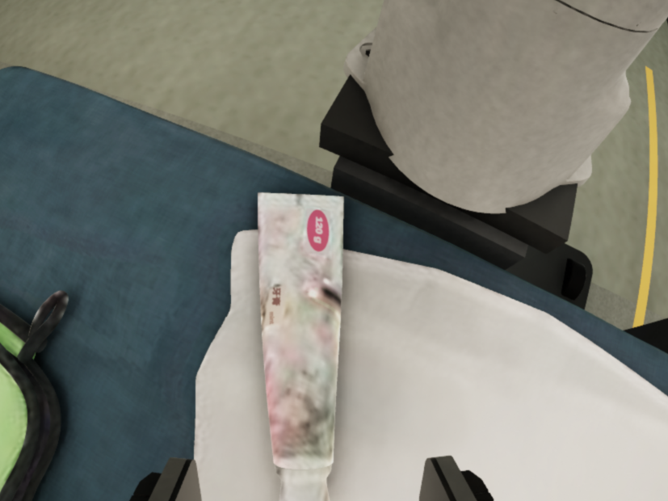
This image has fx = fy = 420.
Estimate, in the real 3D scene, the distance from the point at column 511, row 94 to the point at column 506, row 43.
1.1 in.
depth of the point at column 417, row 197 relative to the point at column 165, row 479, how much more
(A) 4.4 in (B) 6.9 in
B
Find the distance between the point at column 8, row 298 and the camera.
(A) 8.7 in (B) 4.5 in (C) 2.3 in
A
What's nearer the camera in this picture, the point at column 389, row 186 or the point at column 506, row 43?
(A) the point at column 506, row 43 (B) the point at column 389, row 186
A
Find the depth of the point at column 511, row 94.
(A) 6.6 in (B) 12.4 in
A
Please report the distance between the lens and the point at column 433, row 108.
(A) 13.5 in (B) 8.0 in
B
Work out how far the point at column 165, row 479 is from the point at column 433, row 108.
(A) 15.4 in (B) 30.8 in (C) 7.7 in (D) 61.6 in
C
